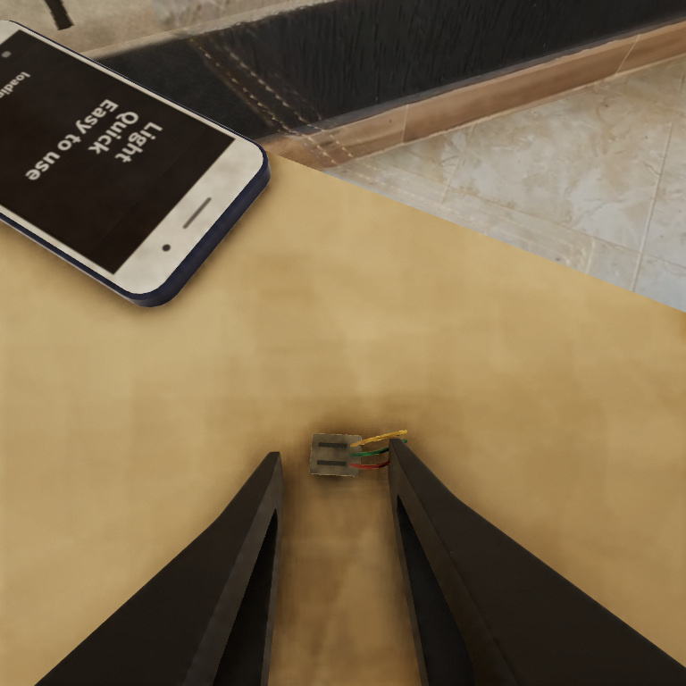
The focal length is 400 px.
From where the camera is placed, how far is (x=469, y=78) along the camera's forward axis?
634mm

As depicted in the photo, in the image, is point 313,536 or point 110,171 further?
point 110,171

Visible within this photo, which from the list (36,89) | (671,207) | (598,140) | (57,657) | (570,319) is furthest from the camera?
(598,140)

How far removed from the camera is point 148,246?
0.133 metres

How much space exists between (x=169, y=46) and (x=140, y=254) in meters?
0.452

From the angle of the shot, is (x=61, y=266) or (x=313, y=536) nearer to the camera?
(x=313, y=536)

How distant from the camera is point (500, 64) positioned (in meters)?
0.633

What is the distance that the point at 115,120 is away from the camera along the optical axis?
150mm

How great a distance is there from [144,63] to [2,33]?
35.0 centimetres

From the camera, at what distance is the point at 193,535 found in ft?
0.369

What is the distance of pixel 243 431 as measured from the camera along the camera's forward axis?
122 mm

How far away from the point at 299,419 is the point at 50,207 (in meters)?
0.114

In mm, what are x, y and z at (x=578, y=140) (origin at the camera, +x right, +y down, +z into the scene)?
(413, -355, 693)

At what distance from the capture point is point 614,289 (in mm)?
137

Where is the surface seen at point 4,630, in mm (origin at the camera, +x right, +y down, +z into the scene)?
(-90, 77, 105)

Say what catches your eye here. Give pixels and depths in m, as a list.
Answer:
- white smartphone (112,197): 0.139 m
- small grey connector (345,459): 0.110 m

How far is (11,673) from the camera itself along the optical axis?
4.02 inches

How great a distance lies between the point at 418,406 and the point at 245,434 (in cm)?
5.5
